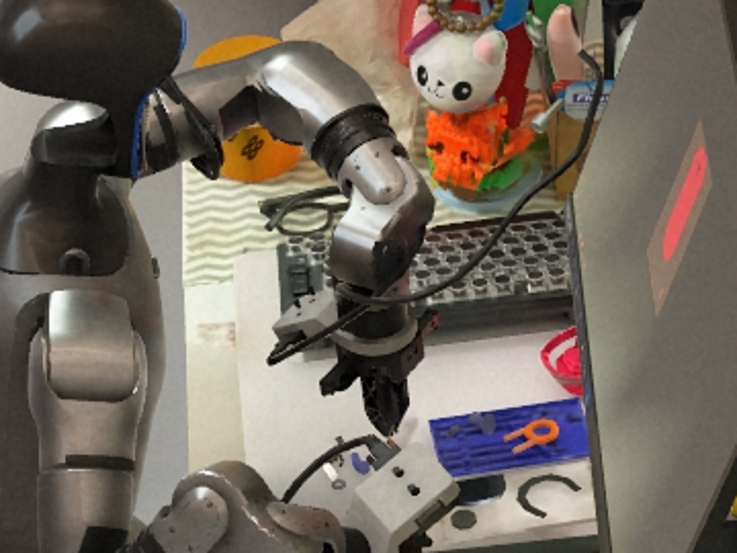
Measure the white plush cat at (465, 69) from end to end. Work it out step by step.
True span ≈ 8.4 cm
Edges: (411, 74), (505, 66)
Apparent span = √((505 - 411)² + (74 - 66)²) = 94 px
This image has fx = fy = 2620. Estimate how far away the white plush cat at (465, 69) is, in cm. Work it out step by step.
Depth = focal length · true span / apparent span = 2620 · 8.4 / 94 = 234.1 cm
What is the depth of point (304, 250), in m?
2.376
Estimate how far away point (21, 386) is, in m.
1.884
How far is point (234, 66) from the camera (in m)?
2.070
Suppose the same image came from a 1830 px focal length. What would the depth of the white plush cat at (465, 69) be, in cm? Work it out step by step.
Depth = focal length · true span / apparent span = 1830 · 8.4 / 94 = 163.5 cm
